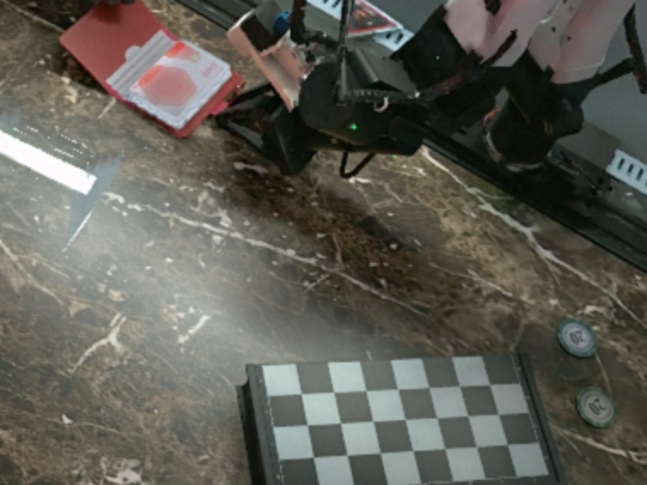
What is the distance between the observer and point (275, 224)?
1.10m

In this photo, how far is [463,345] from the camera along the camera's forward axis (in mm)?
1081

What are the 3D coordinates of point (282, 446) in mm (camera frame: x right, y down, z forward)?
(-31, 156, 935)

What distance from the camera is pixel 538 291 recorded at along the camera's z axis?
44.81 inches

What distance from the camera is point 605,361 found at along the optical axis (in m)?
1.11

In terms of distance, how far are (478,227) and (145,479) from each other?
0.41 metres

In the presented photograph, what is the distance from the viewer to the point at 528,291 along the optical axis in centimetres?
113.5

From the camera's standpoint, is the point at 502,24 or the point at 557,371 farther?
the point at 557,371

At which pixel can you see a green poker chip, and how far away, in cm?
(601, 412), 107.4 cm

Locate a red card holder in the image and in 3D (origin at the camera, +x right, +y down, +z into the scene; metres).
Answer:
[127, 36], at (-0.190, -0.199, 1.166)

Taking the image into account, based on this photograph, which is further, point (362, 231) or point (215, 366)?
point (362, 231)

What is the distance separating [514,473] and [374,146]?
294 mm

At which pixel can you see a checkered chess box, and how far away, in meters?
(402, 449), 0.961 meters

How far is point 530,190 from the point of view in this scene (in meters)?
1.20

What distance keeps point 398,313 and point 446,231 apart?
4.39 inches

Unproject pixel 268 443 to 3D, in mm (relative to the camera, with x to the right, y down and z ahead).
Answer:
(-42, 153, 934)

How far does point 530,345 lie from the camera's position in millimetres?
1100

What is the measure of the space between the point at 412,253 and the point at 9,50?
0.42 meters

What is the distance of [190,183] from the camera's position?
110.4cm

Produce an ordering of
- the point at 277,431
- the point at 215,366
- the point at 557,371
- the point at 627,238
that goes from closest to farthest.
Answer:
the point at 277,431, the point at 215,366, the point at 557,371, the point at 627,238
